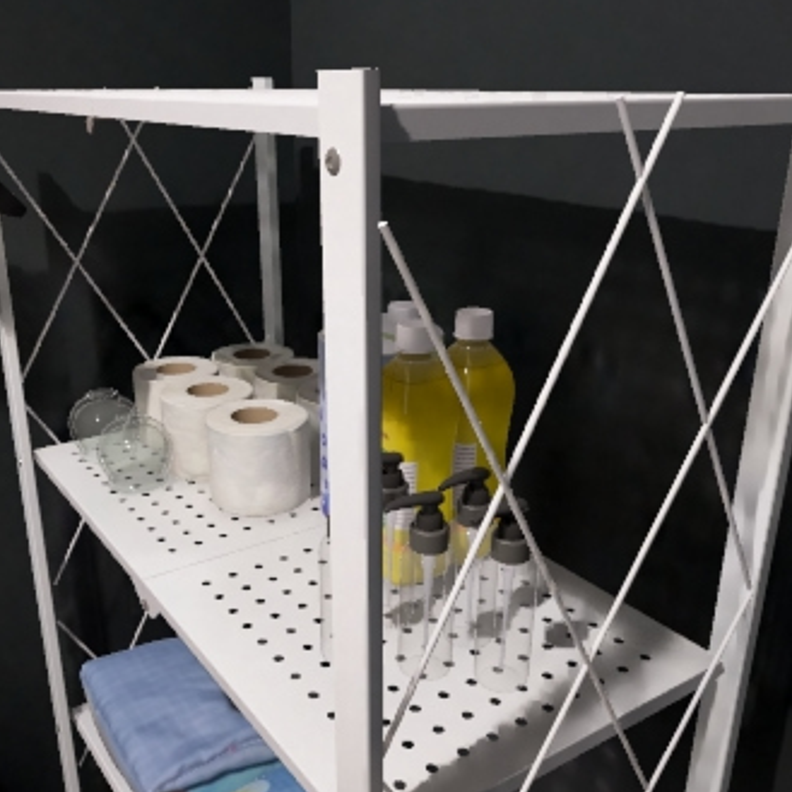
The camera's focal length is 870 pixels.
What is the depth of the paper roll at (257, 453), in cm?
92.9
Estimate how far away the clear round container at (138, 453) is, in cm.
91.3
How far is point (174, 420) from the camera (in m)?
0.916
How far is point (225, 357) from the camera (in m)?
1.056
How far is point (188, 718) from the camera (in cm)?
93.4
